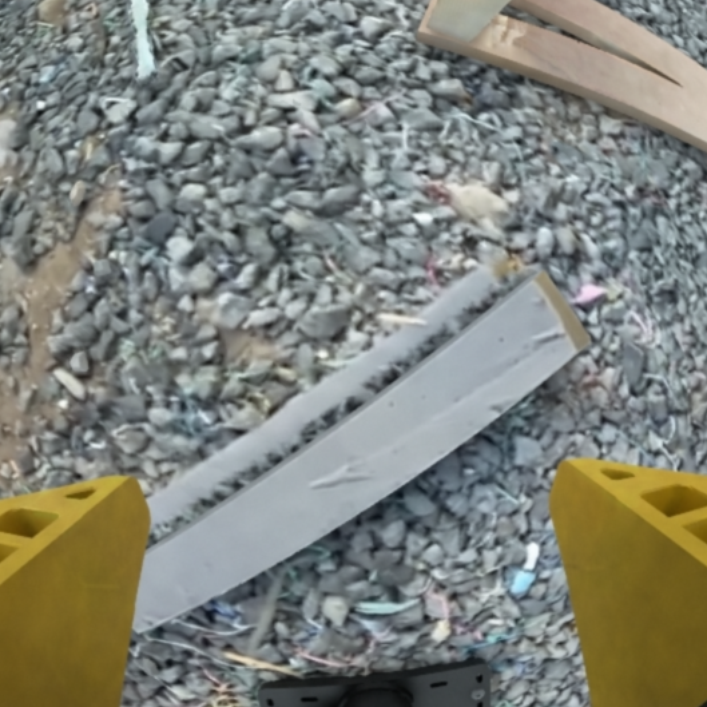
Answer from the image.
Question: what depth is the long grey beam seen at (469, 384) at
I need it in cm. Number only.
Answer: 32.5

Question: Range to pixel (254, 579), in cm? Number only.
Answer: 36.5

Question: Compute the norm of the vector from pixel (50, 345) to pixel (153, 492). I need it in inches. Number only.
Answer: 6.0

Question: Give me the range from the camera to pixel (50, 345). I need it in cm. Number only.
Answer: 35.8

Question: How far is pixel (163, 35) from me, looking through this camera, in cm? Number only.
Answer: 35.7

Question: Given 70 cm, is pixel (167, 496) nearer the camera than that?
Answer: yes

